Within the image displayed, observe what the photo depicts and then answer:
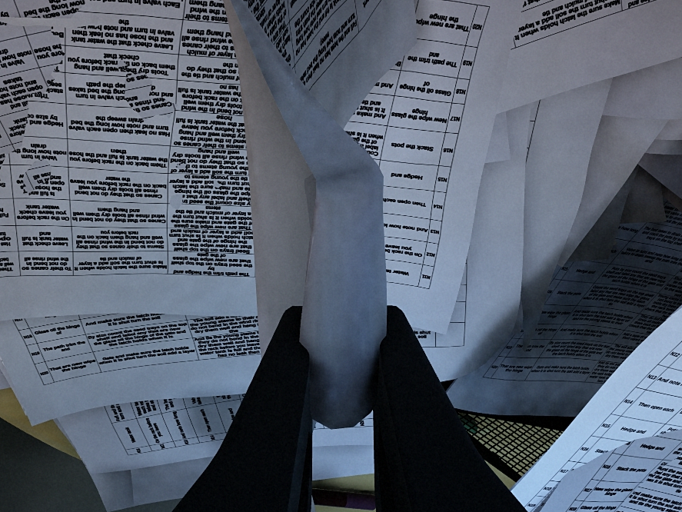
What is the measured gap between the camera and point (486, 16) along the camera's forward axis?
382 millimetres

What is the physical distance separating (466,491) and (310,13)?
234mm

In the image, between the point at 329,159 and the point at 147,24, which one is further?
the point at 147,24

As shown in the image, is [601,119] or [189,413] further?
[189,413]

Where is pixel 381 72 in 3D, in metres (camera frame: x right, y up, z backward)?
(0.016, 0.072, -0.362)

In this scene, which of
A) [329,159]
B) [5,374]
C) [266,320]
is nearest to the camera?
[329,159]

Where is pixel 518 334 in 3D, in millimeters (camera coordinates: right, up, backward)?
(103, -45, -538)

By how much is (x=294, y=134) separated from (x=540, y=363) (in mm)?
489

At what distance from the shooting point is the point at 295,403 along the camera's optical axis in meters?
0.098

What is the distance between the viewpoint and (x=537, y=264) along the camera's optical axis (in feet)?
1.588

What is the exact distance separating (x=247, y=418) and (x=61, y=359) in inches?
16.95

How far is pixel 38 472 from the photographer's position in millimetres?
1334

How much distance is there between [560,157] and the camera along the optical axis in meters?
0.429

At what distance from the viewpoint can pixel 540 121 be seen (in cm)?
41.8

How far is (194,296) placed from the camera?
0.471 metres

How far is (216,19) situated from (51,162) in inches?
3.99

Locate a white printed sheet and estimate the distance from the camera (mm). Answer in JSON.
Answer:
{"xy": [552, 54], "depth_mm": 396}

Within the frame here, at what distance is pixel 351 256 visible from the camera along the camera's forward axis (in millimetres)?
105
